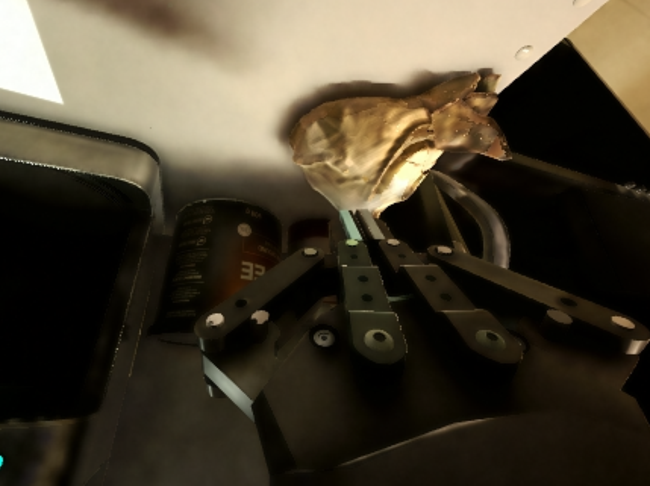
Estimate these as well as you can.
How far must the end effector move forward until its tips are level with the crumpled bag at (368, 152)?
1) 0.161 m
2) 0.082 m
2
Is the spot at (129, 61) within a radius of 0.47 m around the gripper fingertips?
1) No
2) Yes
2
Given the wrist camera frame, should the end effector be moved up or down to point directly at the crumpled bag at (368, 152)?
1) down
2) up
2
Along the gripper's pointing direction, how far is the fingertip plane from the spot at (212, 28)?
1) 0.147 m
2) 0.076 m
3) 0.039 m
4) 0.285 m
2
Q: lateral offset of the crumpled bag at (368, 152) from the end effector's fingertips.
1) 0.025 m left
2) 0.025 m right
2
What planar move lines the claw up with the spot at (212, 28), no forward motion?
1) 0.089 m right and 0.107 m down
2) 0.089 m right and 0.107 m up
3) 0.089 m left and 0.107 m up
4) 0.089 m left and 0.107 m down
3
